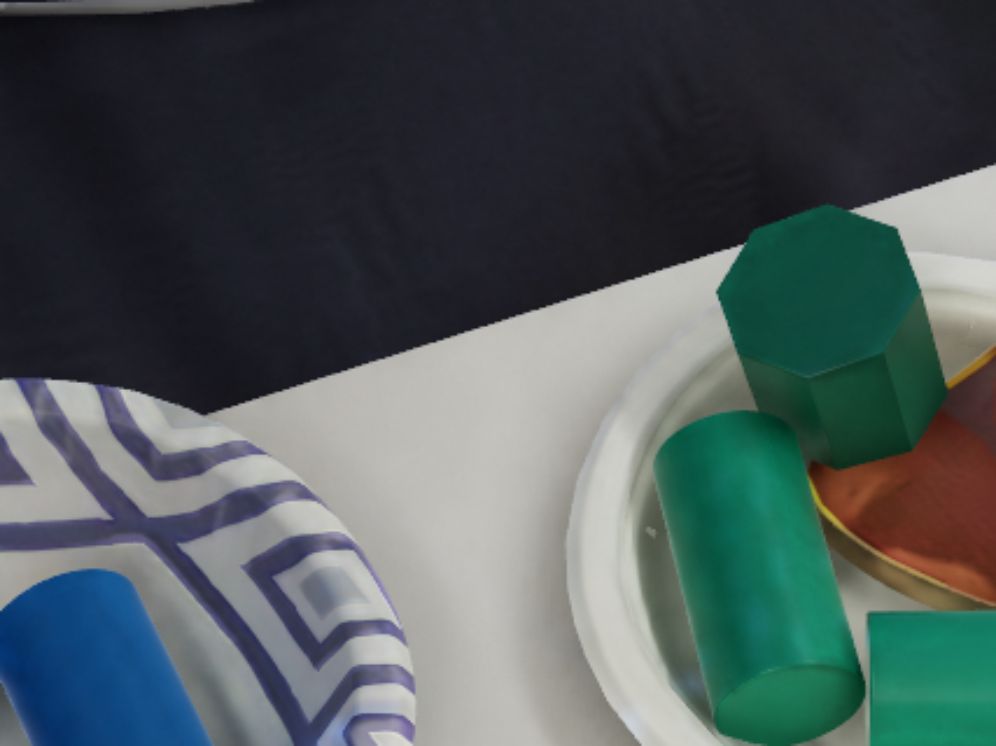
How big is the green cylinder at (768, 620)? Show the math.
Real size ≈ 6.6 cm
Edges: (717, 413), (799, 743)
Size in pixels = √((799 − 717)² + (743 − 413)²) = 340 px
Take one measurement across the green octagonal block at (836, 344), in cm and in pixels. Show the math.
Real size ≈ 5.2 cm
Edges: (793, 217), (876, 459)
Size in pixels = √((876 − 793)² + (459 − 217)²) = 256 px
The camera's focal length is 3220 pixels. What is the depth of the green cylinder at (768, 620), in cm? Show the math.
Distance = focal length × real size / size in pixels = 3220 × 6.6 / 340 = 62.5 cm
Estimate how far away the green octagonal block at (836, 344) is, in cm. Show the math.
Distance = focal length × real size / size in pixels = 3220 × 5.2 / 256 = 65.4 cm
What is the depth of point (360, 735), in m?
0.572
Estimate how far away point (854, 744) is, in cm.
62.2
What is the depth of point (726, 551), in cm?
61.0
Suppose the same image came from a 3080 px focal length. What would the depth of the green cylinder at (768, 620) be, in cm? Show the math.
Distance = focal length × real size / size in pixels = 3080 × 6.6 / 340 = 59.8 cm
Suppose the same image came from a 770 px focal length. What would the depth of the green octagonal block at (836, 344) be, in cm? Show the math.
Distance = focal length × real size / size in pixels = 770 × 5.2 / 256 = 15.6 cm
